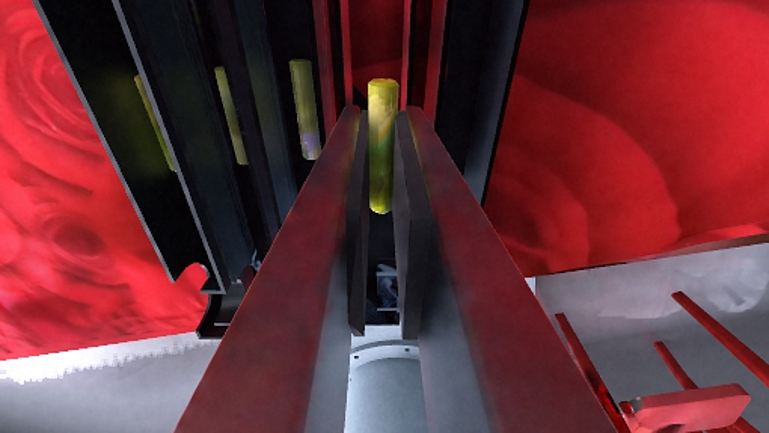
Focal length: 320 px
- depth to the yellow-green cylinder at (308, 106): 11.9 cm
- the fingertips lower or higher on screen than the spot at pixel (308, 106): Lower
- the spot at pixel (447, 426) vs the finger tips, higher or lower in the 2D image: Lower
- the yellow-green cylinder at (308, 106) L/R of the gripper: Left
